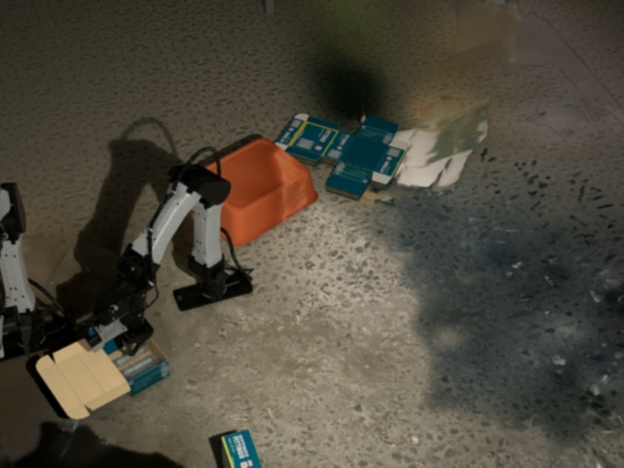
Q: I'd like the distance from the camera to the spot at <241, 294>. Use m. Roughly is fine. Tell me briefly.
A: Close to 2.2 m.
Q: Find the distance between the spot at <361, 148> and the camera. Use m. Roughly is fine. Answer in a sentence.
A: That's 2.6 m.
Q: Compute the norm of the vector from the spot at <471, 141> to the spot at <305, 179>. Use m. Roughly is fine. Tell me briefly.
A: Approximately 0.6 m.
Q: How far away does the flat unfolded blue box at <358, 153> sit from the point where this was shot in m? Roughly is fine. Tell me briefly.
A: Approximately 2.6 m.
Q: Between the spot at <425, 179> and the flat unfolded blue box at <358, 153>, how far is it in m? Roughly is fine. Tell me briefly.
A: About 0.2 m apart.
